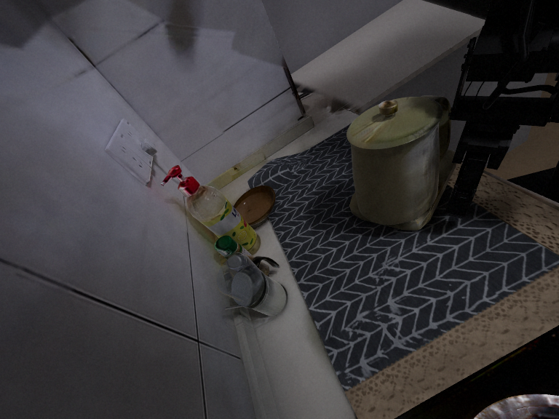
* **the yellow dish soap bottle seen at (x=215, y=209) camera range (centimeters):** 48
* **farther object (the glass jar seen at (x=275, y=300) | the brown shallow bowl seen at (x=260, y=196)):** brown shallow bowl
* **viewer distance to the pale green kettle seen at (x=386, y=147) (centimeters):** 33
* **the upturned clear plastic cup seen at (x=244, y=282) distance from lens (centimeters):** 38
